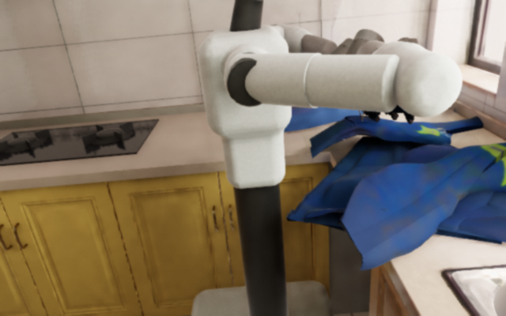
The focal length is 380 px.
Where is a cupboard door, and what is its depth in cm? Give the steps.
Location: (173, 249)
Endpoints: (126, 251), (226, 237)
Apparent size = √((226 − 126)² + (251 − 237)²) = 101 px
Physical size ≈ 39.8 cm
Depth = focal length × physical size / apparent size = 380 × 39.8 / 101 = 149.7 cm
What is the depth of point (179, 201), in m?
1.40
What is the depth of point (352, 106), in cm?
56.9
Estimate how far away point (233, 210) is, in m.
1.42
